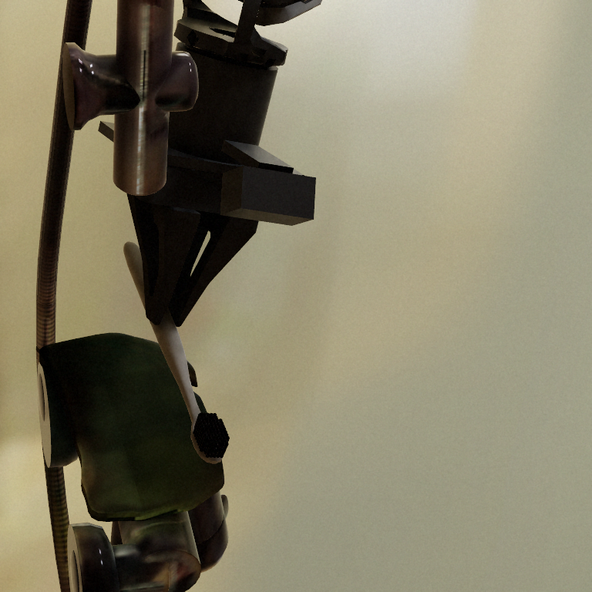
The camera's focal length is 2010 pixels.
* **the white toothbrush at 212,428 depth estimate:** 1.063 m
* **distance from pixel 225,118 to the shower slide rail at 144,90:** 0.126 m
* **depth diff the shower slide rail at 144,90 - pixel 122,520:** -0.154 m
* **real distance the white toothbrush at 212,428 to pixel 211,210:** 0.120 m
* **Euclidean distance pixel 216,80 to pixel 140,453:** 0.216 m
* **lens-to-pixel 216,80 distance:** 1.076 m
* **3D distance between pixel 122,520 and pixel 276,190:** 0.216 m
